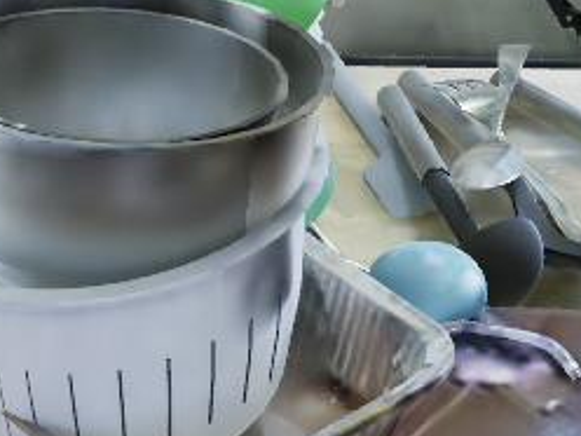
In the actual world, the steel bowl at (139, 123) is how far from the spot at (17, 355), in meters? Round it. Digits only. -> 0.2
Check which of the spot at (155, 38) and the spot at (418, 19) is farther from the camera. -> spot at (418, 19)
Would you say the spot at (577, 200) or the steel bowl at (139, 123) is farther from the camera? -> spot at (577, 200)
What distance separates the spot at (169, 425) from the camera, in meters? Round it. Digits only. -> 2.6
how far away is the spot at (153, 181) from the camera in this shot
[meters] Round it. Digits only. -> 2.5
